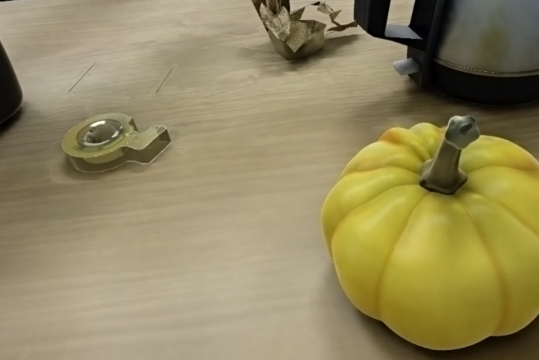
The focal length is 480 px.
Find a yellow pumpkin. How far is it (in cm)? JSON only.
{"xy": [431, 206], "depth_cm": 22.6}
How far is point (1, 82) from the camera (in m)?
0.400
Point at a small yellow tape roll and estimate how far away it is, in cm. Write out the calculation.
Pixel: (115, 131)
Edges: (63, 149), (167, 132)
Size in pixels = √((167 - 63)² + (149 - 132)²) = 105 px
True size ≈ 7.7 cm
Distance from the camera = focal length × true size / size in pixels = 480 × 7.7 / 105 = 35.2 cm
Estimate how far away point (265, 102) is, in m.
0.422
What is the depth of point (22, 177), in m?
0.367
